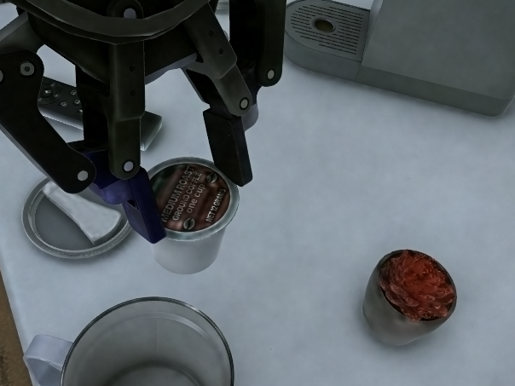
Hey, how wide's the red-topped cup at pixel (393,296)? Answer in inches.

around 2.9 inches

